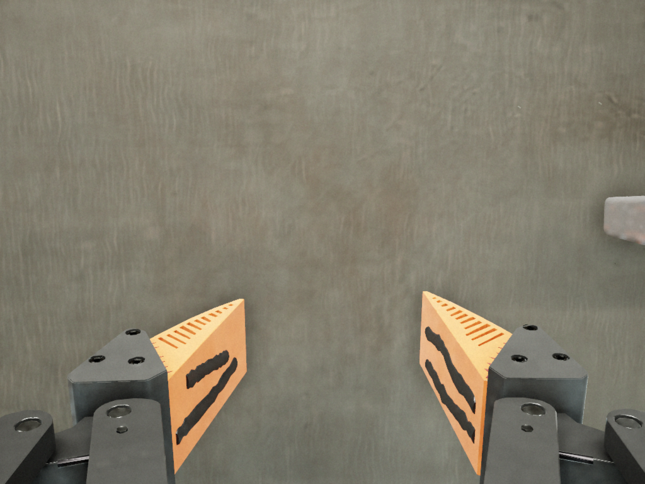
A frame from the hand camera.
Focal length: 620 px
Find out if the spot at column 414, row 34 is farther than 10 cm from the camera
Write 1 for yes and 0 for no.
1
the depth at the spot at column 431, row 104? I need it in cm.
21.3 cm
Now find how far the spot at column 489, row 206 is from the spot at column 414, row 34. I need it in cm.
6.5 cm
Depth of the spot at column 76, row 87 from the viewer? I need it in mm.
205 mm
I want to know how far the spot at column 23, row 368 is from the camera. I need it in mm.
218 mm
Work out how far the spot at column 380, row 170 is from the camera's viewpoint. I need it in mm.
215 mm
